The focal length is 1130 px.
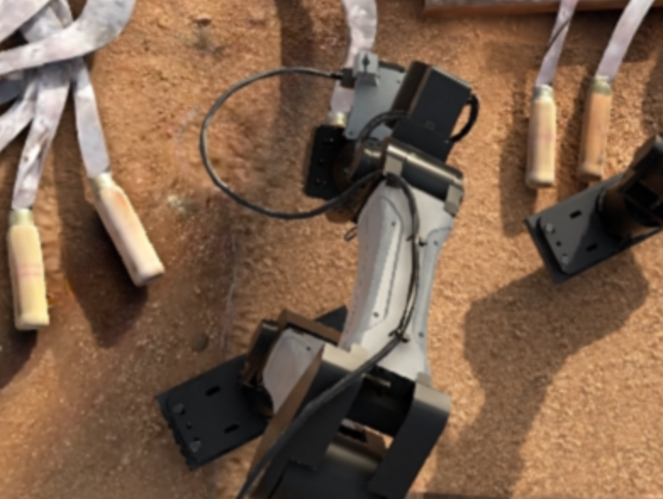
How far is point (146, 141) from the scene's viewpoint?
1.183m

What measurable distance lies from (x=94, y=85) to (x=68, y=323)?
247mm

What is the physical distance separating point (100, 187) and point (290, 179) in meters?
0.203

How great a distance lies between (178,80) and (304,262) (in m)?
0.231

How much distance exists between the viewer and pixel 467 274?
48.96 inches

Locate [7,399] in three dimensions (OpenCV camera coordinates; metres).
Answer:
(-0.308, 0.143, 1.091)

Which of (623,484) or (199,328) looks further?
(623,484)

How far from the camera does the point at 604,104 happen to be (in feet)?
4.253

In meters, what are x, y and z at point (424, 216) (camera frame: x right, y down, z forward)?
(0.069, -0.024, 0.827)

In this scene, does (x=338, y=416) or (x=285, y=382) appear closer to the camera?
(x=338, y=416)

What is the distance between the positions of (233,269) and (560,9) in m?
0.487

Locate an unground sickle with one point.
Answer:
(363, 14)

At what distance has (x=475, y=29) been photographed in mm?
1312

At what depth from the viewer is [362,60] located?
1.014m

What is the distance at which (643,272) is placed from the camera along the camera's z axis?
129.9 cm

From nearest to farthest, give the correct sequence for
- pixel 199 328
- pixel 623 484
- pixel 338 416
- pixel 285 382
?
1. pixel 338 416
2. pixel 285 382
3. pixel 199 328
4. pixel 623 484

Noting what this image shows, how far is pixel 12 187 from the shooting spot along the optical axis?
1.138 m

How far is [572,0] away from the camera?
51.19 inches
